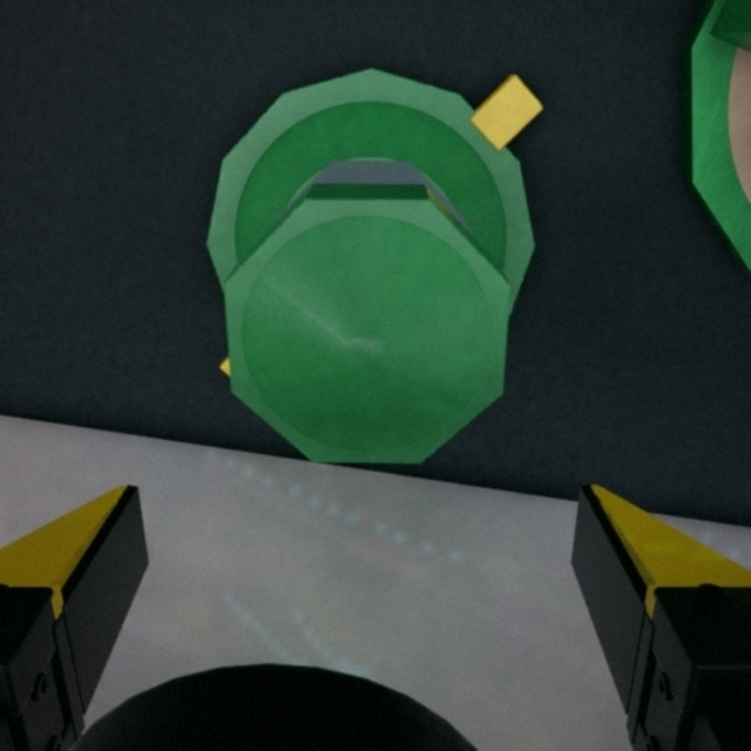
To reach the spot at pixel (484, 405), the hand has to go right.
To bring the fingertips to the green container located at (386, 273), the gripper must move 0.3cm to the right, 3.9cm up and 3.4cm forward.
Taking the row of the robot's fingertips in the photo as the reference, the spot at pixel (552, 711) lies below it.
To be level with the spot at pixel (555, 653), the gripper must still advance 4.5cm.
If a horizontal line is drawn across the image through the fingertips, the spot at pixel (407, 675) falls below it.
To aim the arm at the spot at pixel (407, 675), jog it 0.9cm to the right and 6.4cm down.
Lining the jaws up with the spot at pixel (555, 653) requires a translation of 5.1cm to the right and 7.2cm down.
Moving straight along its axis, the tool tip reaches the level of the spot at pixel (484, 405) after 3.8cm.
